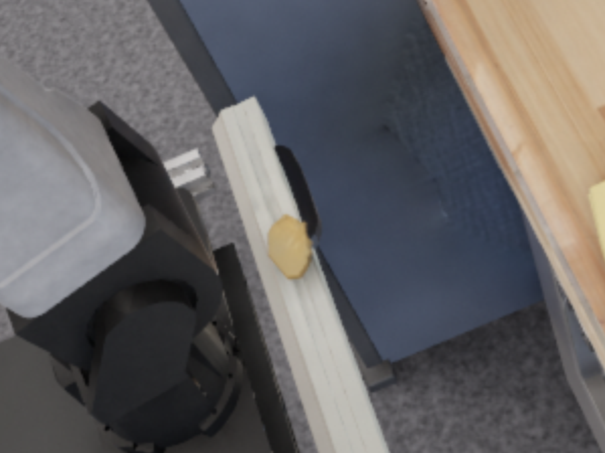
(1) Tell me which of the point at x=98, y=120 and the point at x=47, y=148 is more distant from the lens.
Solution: The point at x=98, y=120
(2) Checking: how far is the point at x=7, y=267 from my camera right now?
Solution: 39.1 cm
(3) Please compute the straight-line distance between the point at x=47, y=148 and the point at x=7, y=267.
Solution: 4.6 cm
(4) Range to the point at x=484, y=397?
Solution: 116.4 cm
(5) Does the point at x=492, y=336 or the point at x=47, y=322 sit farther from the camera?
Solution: The point at x=492, y=336
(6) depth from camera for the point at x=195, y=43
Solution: 76.3 cm
